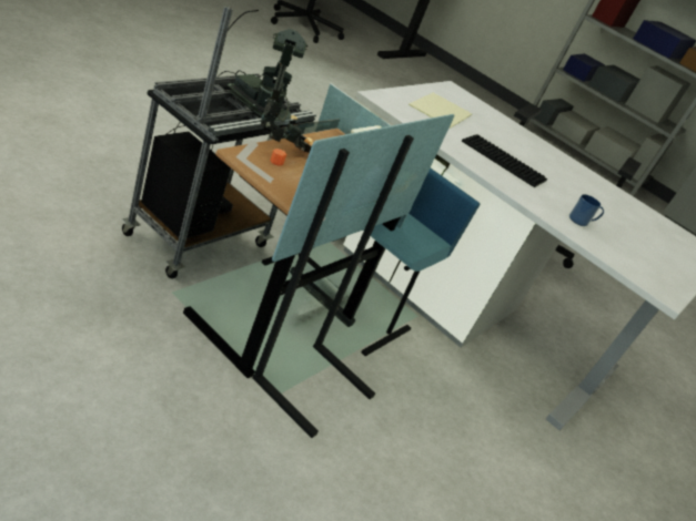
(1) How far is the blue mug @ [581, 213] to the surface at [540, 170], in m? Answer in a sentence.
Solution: The distance separating the blue mug @ [581, 213] and the surface at [540, 170] is roughly 0.40 m.
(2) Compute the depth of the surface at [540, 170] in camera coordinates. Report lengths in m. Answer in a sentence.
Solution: The distance between the lens and the surface at [540, 170] is 2.85 m.
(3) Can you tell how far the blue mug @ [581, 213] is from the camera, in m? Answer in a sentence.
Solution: The range from the camera to the blue mug @ [581, 213] is 2.51 m.
